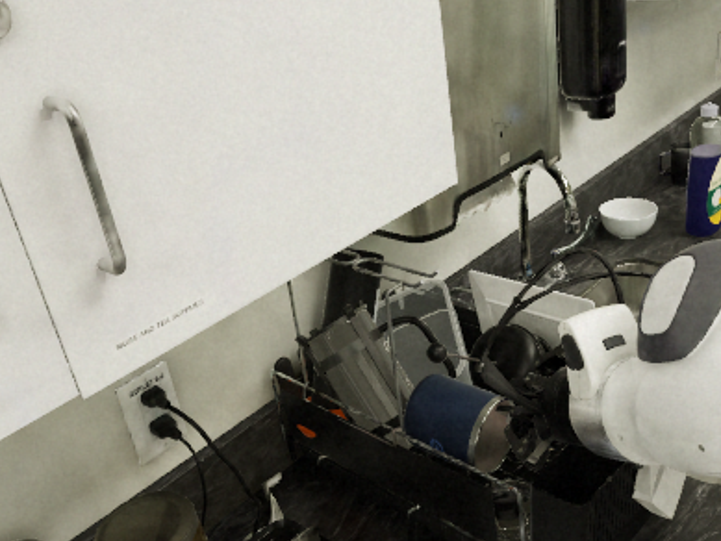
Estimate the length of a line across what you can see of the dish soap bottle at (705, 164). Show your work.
Physical size ≈ 24.1 cm
Edge pixels: (703, 236), (707, 116)
Apparent size = √((707 − 703)² + (236 − 116)²) = 120 px
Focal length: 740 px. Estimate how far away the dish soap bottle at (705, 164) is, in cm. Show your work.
Distance from the camera = focal length × physical size ÷ apparent size = 740 × 24.1 ÷ 120 = 148.6 cm
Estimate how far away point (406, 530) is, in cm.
92.4
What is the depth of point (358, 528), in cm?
94.0
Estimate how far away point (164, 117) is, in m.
0.471
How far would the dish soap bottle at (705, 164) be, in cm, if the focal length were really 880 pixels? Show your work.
Distance from the camera = focal length × physical size ÷ apparent size = 880 × 24.1 ÷ 120 = 176.7 cm
